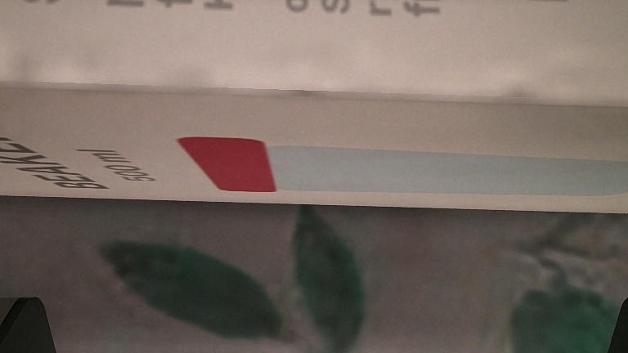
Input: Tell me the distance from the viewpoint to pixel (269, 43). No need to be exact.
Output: Relative to the camera, pixel (269, 43) sits at a depth of 0.07 metres.
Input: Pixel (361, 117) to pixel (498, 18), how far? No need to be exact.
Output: From pixel (361, 117) to pixel (498, 18) it is 0.02 metres.
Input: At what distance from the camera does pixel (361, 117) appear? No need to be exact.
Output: The camera is separated from pixel (361, 117) by 0.07 metres.
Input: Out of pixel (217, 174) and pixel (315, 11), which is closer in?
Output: Pixel (217, 174) and pixel (315, 11) differ in depth, and the closer of them is pixel (315, 11).
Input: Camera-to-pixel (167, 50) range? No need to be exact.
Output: The camera is separated from pixel (167, 50) by 0.07 metres.
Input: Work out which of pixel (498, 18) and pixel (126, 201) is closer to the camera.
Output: Checking pixel (498, 18) against pixel (126, 201), the one with less depth is pixel (498, 18).
